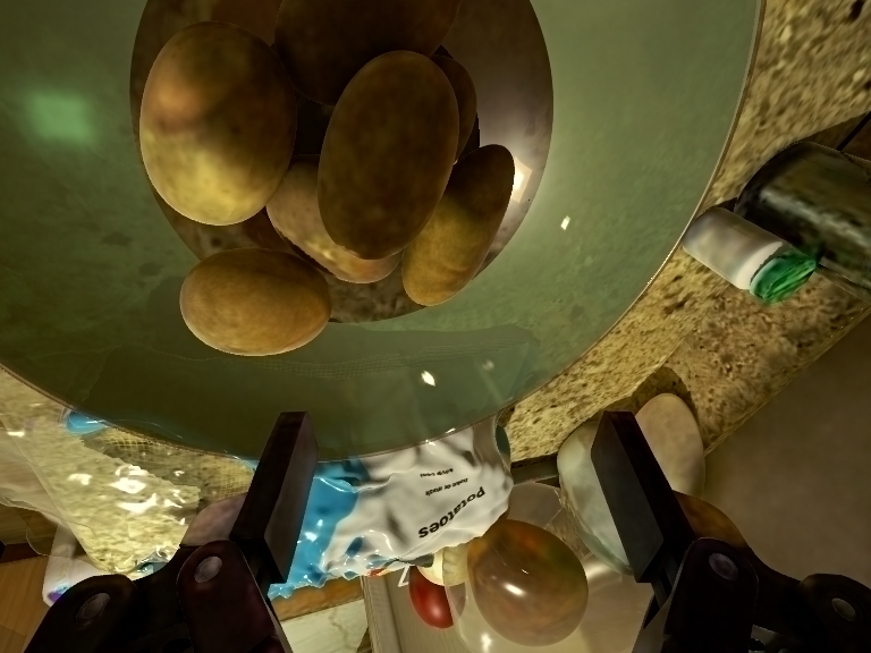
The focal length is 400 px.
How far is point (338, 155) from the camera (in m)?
0.14
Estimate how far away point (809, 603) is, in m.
0.07
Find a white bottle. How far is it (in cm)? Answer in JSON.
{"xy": [712, 231], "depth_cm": 33.4}
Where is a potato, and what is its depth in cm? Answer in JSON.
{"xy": [230, 286], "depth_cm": 16.7}
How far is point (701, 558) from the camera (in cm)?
7.8
